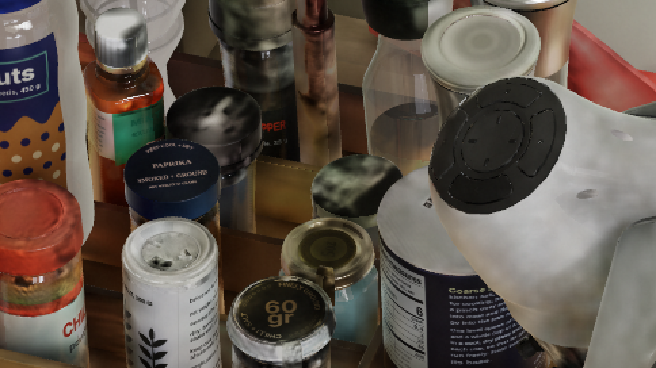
Between the surface at column 610, row 347 and the surface at column 476, row 87, the nearer to the camera turns out to be the surface at column 610, row 347.
The white spice shaker at column 179, row 295 is at a depth of 2.65 metres.
The camera is separated from the surface at column 613, row 142 by 2.27 metres.
The z-distance from the camera to the surface at column 240, row 219 is 2.79 metres.
From the viewpoint of this photo, the surface at column 357, row 282 is 2.69 metres away.
The white spice shaker at column 179, row 295 and the surface at column 357, row 282 are 0.10 metres apart.
The z-distance from the camera to the surface at column 115, row 237 is 2.80 metres.
Looking through the camera, the surface at column 438, row 269 is about 2.60 metres away.
